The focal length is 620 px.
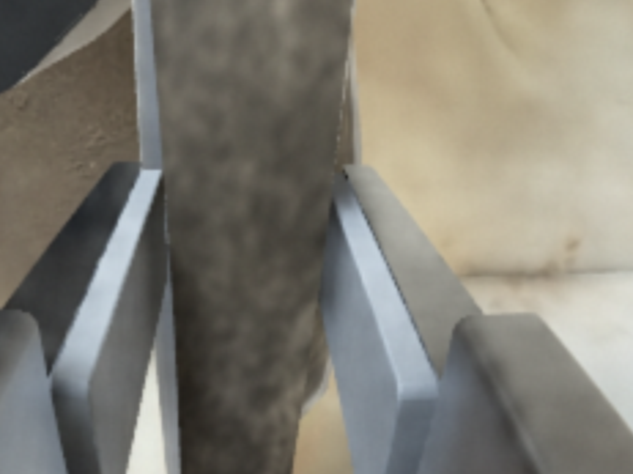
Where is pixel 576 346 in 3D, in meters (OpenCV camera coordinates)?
(0.137, 0.057, 0.304)

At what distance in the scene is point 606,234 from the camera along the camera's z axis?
36.4 centimetres

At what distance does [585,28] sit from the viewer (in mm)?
308

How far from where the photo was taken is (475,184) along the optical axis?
1.114ft

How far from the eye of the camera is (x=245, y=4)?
6.0 centimetres

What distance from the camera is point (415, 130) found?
1.058 ft

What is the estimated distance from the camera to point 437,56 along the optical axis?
30.7cm

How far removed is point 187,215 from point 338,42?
0.026 meters

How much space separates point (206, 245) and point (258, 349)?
16 mm

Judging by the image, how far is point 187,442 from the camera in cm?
8.3

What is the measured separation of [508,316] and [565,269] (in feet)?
1.182

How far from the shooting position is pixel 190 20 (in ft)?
0.199

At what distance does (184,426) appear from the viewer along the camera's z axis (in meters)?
0.082

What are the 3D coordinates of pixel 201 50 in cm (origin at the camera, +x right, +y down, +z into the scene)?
(-1.2, -1.9, 6.2)

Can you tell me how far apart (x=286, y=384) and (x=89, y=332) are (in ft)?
0.130

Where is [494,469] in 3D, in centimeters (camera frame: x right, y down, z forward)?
(1.0, 1.3, 3.3)
